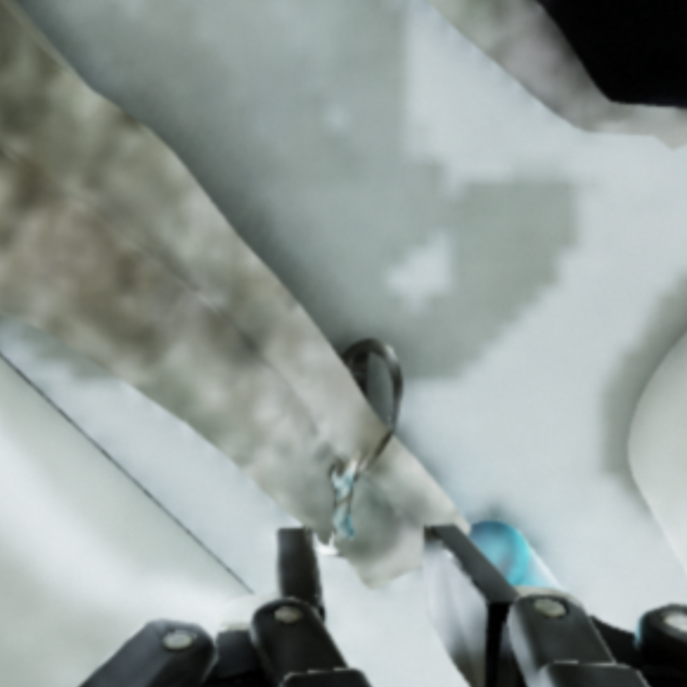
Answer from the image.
Input: is the long flat strip located at (197, 320) closer than 300 millimetres to the camera
Output: yes
Input: How far is the spot at (647, 268) from where the picture was taken (mm)? Spell it out.
Output: one hundred eighty-five millimetres
Input: Seen from the camera, which is farther off, the spot at (335, 555) or the spot at (510, 138)?
Output: the spot at (335, 555)
Input: Report the depth value at the spot at (382, 245). In mm, please. Spell it out.
Output: one hundred seventy-one millimetres
Input: From the camera, how far is the spot at (344, 292) (mm)? Spell it out.
Output: one hundred seventy-eight millimetres
Input: Tell me: the spot at (354, 278) or the spot at (467, 652), which is nearer the camera?
Output: the spot at (467, 652)
